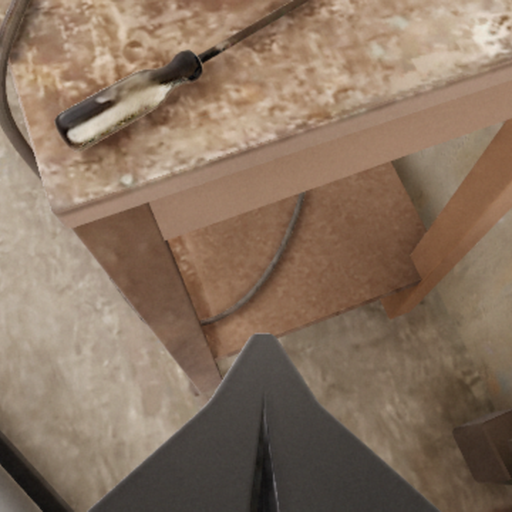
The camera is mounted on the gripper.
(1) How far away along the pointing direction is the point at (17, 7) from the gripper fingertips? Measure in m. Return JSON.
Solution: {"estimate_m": 0.209}
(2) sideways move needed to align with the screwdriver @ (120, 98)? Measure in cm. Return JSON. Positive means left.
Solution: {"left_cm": 6.0}
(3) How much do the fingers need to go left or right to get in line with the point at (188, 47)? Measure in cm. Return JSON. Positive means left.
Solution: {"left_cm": 3.5}
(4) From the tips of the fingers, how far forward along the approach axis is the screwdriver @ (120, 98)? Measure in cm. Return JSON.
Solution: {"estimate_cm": 16.0}
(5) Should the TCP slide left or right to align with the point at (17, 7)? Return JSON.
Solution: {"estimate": "left"}
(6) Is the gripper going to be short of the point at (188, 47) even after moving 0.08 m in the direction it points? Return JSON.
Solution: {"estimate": true}
